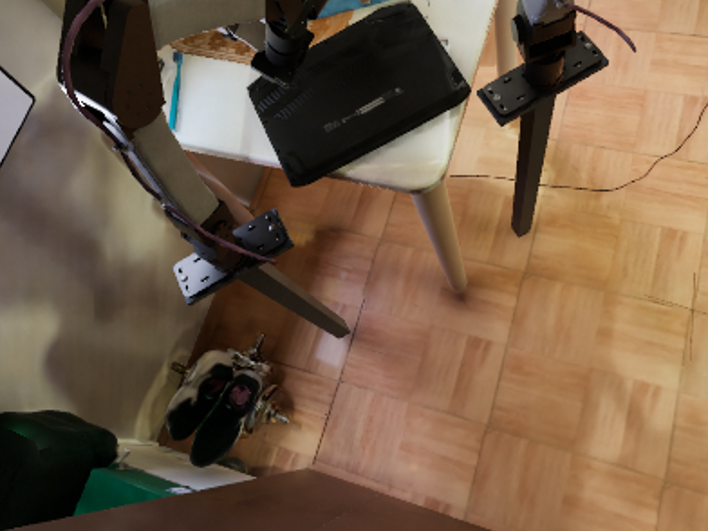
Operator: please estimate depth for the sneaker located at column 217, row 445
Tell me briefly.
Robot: Depth: 136.2 centimetres.
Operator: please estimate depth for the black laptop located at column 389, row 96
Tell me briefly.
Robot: Depth: 92.0 centimetres.
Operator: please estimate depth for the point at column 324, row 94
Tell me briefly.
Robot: Depth: 95.8 centimetres.
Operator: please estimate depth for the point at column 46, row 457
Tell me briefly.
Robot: Depth: 96.5 centimetres.
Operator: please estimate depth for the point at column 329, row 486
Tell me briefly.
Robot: Depth: 128.0 centimetres.
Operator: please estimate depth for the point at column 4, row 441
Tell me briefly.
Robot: Depth: 98.2 centimetres.
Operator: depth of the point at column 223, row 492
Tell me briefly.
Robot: Depth: 96.1 centimetres.
